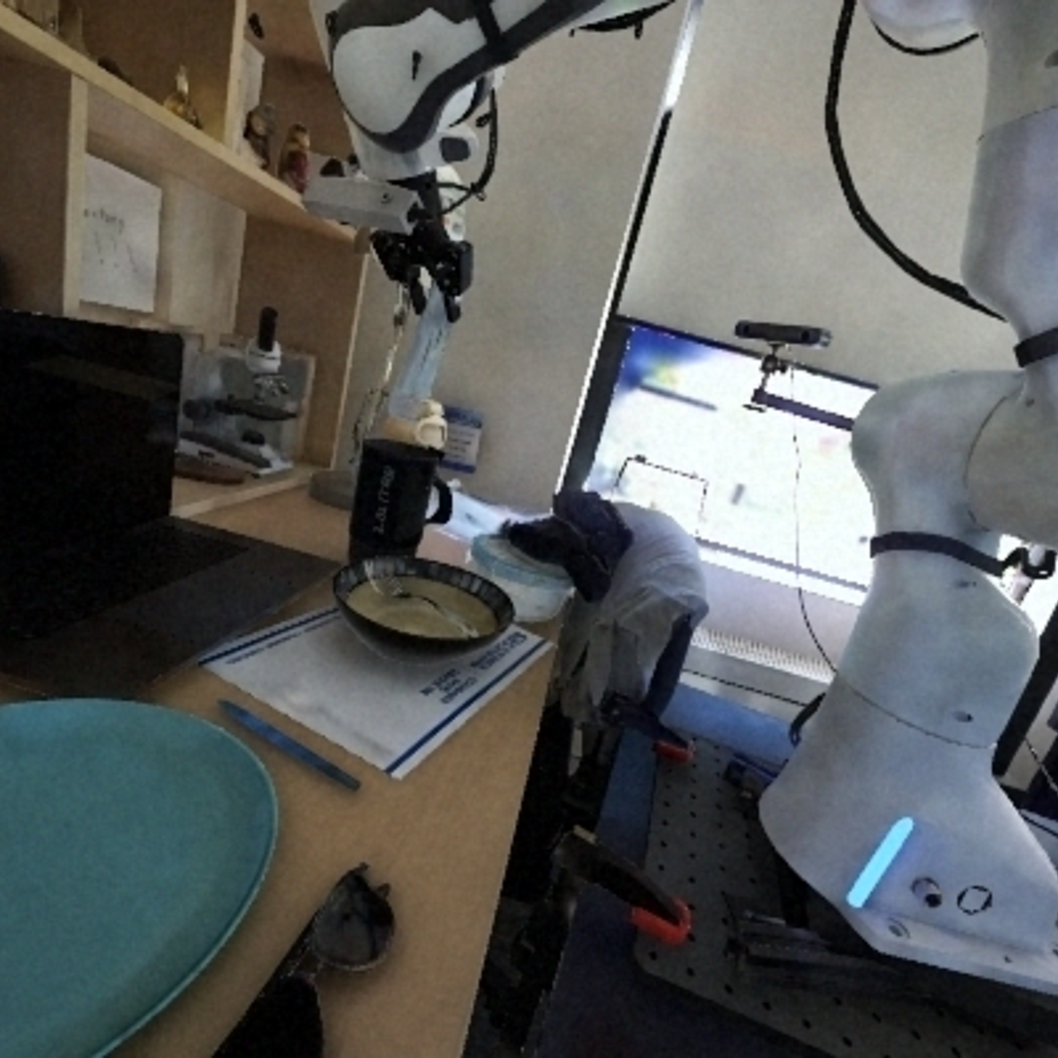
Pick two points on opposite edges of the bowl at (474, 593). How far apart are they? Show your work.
Physical span ~ 18.7 cm
Edge pixels: (336, 599), (510, 624)
Apparent span = sqrt((510 - 336)**2 + (624 - 599)**2) = 176 px
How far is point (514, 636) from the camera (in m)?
0.71
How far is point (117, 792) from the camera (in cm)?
35.4
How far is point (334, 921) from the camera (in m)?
0.30
